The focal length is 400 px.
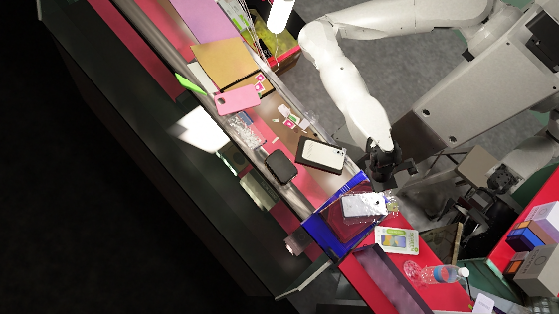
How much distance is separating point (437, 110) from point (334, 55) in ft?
1.242

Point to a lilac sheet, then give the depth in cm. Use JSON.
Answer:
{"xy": [191, 6], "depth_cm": 147.7}

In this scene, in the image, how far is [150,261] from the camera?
2176mm

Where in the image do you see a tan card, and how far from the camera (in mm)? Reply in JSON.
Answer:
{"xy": [227, 54], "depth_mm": 1443}

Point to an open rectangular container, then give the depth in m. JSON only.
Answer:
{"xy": [412, 311], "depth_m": 1.204}

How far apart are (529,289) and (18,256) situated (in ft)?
8.254

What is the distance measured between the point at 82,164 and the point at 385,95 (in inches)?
79.76

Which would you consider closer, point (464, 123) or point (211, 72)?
point (464, 123)

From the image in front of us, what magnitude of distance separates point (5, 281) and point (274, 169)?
161.2 cm

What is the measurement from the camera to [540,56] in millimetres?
931

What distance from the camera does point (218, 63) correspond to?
4.673 ft

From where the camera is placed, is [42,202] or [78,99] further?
[78,99]

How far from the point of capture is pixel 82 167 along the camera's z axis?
225.3 centimetres

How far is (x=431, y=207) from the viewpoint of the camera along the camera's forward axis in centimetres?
267.5

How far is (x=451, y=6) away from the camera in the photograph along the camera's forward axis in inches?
42.42

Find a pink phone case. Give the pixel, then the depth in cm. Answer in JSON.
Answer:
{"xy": [250, 99], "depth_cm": 140.0}

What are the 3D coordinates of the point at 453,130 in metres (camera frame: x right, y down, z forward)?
(0.546, -0.083, 1.257)

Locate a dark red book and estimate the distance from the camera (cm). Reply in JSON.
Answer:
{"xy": [330, 216], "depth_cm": 130.5}

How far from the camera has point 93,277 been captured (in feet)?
6.853

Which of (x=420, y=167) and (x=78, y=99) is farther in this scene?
(x=420, y=167)

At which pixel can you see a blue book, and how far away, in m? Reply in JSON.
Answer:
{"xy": [334, 245], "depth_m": 1.300}

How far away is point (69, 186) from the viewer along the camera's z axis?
220.6cm

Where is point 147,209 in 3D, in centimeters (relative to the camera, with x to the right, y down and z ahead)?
(-74.0, 29.4, 226.0)
